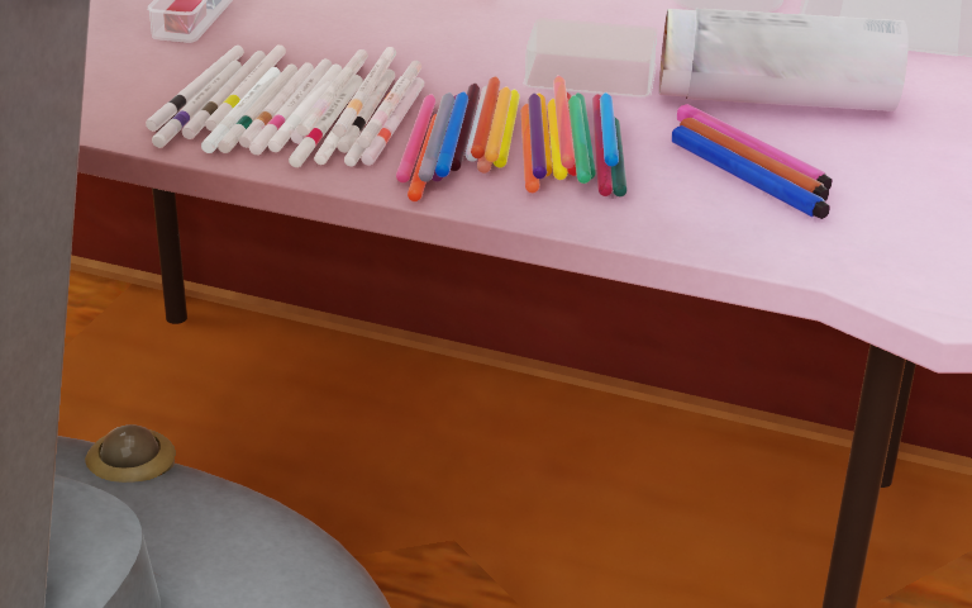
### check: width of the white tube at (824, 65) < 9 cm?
Yep

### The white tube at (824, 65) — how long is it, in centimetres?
Around 16.4 cm long.

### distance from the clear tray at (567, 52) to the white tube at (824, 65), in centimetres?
The distance is about 17.7 cm.

